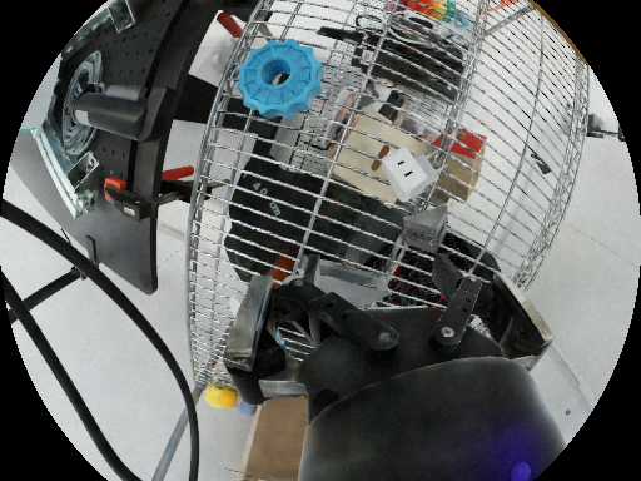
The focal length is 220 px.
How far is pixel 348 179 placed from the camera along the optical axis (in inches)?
16.19

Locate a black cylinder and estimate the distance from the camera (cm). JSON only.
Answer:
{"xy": [115, 108], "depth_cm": 11.6}

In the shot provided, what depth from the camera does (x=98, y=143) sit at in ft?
0.55

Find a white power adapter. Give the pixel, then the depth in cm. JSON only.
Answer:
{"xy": [405, 184], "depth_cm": 18.0}

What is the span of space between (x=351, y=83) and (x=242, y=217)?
26.93 inches

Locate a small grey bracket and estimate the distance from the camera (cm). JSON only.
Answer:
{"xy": [436, 233], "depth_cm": 20.3}

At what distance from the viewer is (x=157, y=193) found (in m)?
0.21

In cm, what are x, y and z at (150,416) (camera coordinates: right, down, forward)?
(-43.5, 45.1, 31.6)

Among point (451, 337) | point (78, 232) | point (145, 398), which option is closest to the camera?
point (451, 337)

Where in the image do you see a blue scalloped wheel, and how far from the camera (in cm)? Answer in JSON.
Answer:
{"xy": [259, 64], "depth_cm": 15.2}

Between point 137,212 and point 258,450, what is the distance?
329 mm

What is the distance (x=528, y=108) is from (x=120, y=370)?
201.1 centimetres

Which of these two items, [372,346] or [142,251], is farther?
[142,251]

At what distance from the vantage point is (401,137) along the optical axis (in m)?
0.38

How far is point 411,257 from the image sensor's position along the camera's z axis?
43.2cm

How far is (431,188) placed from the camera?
0.729 ft

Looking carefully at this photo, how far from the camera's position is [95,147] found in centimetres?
16.9

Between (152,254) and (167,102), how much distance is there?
0.653 feet

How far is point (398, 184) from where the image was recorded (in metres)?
0.18

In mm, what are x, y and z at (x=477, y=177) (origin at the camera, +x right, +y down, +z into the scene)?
(373, -150, 418)

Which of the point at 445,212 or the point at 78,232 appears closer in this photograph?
the point at 445,212
